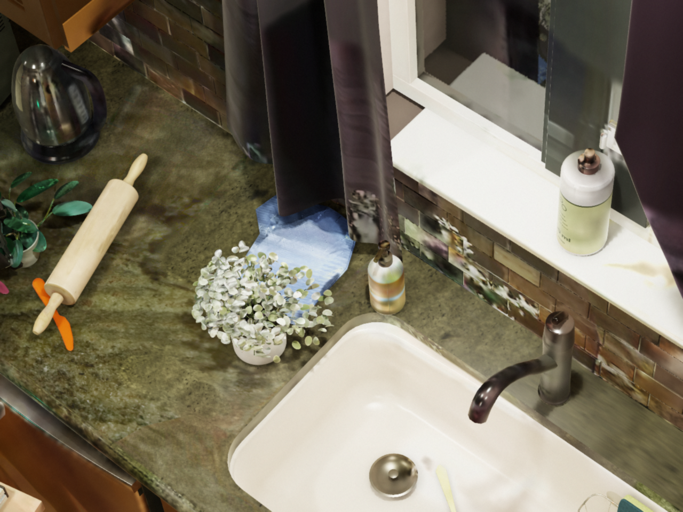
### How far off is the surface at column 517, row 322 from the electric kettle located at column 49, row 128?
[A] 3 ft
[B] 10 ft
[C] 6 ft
A

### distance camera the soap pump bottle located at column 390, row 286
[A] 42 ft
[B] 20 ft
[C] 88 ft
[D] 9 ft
D

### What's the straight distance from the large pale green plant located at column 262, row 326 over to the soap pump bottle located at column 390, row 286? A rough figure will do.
1 ft

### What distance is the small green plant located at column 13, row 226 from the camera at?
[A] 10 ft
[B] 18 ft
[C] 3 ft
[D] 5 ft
A

